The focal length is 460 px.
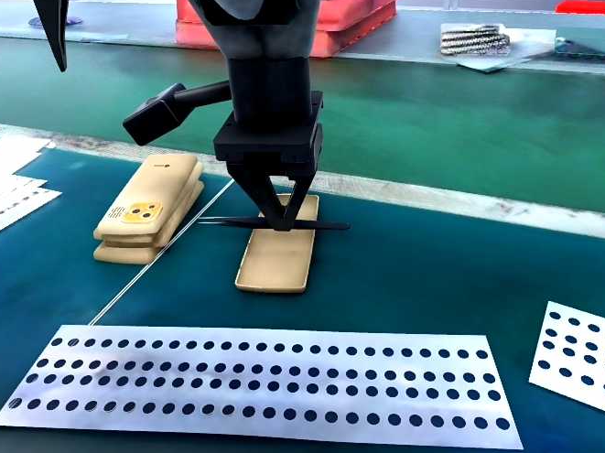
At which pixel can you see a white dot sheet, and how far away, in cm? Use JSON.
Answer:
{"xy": [591, 355], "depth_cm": 29.2}

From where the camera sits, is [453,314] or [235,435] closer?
[235,435]

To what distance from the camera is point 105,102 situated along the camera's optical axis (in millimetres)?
747

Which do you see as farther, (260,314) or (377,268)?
(377,268)

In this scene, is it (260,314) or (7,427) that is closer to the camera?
(7,427)

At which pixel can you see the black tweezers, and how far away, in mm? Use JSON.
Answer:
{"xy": [244, 221], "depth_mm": 394}

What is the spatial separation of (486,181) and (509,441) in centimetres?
29.8

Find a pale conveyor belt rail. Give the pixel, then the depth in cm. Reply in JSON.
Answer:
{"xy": [576, 223], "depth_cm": 41.0}

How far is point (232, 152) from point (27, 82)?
0.759 m

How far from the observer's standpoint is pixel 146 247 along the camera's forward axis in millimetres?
397

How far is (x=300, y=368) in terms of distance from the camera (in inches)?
11.67

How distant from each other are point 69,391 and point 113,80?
701 millimetres

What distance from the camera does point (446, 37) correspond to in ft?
2.853

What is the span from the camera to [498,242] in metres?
0.393

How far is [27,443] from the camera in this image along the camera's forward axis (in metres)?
0.268

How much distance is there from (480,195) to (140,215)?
0.320 meters

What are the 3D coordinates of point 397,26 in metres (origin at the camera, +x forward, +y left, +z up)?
(1.087, -0.228, 0.479)

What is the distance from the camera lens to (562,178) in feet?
1.581

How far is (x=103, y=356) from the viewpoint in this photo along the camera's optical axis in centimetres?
31.2

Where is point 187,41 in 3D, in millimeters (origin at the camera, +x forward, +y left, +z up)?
(1023, 257, 413)
